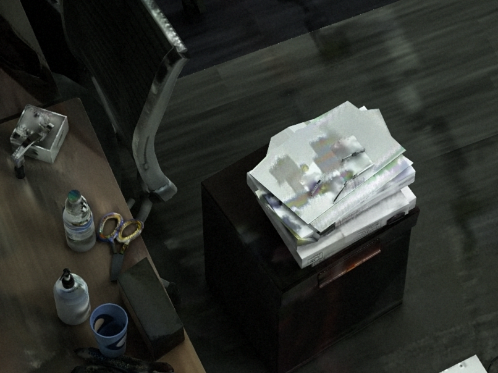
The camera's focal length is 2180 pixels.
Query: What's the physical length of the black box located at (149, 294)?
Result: ~0.19 m
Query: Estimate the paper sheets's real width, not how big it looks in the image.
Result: ~0.31 m
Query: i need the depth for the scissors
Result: ~4.66 m
